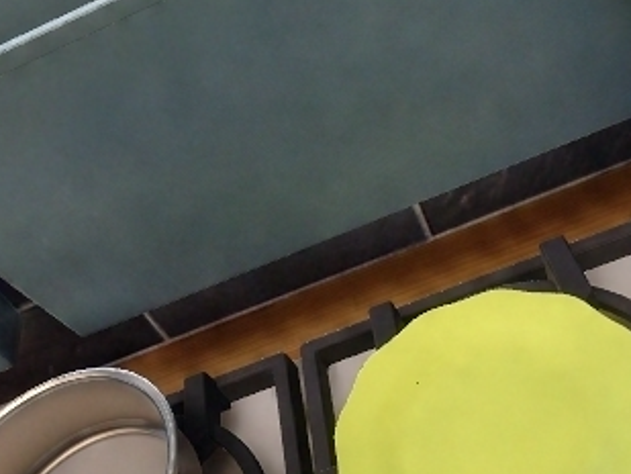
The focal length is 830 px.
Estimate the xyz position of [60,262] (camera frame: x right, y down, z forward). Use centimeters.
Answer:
(-9.1, 0.9, 29.7)

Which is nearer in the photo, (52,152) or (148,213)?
(52,152)

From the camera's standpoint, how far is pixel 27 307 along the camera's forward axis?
0.35 m

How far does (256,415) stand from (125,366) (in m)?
0.09

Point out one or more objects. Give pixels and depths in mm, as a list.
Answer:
- yellow green plate (574, 421): 233 mm

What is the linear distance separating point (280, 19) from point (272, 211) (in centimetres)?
7.6

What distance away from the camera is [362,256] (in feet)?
1.17

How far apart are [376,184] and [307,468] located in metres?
0.10

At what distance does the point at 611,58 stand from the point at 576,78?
0.01 m

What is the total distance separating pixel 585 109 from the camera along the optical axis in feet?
0.94

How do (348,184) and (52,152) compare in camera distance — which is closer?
(52,152)

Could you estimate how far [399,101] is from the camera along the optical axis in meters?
0.27

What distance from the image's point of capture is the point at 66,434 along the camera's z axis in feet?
1.01

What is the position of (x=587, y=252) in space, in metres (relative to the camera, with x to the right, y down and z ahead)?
(0.096, 0.006, 0.292)

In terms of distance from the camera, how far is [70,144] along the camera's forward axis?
0.858 feet

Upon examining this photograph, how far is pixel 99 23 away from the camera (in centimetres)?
23.2

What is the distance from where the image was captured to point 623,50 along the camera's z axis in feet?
0.89
